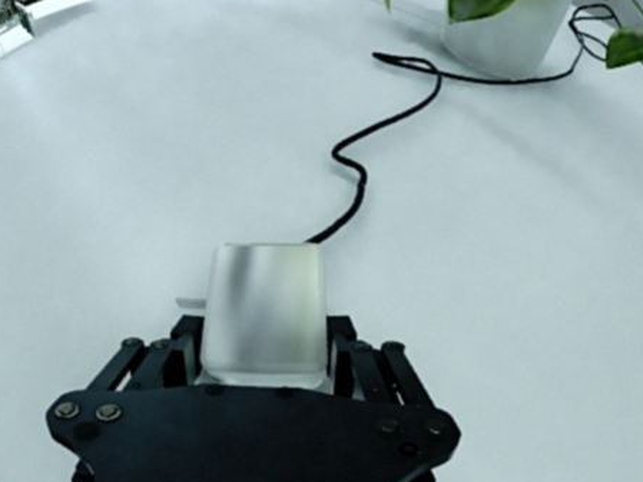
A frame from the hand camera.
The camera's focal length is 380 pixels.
the black cable near (404, 115) horizontal side vs hand:
right
the green potted plant near (514, 16) offset left or right of the gripper:
0.209 m to the right
Tool tip up/down in camera frame to the green potted plant near (514, 16):
up
